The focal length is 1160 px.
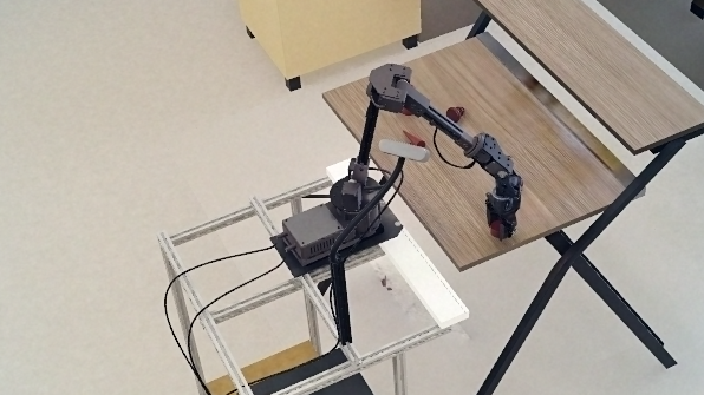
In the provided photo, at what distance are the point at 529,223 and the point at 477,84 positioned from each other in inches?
18.03

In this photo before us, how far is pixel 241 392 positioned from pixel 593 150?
928 millimetres

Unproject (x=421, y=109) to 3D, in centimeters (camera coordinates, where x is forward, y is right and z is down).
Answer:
(209.5, 12.5, -16.1)

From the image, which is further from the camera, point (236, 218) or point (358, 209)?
point (236, 218)

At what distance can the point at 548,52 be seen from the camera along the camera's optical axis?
252.7 cm

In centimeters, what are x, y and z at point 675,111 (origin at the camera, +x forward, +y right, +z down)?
(236.1, 65.9, -17.6)

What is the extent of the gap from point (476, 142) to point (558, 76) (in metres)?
0.424

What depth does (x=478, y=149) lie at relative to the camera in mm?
2125

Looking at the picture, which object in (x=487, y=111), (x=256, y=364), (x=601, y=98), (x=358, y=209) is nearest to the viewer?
(x=358, y=209)

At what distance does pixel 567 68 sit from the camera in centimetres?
248.2

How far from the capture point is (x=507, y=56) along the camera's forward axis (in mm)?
2724

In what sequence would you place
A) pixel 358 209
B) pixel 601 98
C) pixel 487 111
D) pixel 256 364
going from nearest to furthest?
pixel 358 209 → pixel 601 98 → pixel 487 111 → pixel 256 364

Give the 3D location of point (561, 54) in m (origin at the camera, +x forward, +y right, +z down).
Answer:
(2.518, 0.457, -0.311)

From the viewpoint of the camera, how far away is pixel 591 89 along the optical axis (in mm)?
2429

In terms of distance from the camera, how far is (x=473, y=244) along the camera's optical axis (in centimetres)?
230.7

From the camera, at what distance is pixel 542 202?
2379 mm

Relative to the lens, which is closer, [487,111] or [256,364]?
[487,111]

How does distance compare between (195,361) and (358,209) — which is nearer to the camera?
(358,209)

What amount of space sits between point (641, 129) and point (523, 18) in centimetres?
44.2

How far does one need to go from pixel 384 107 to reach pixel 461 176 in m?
0.439

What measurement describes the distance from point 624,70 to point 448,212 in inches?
19.57

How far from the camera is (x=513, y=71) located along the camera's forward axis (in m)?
2.682

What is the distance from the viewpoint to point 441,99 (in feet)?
8.642
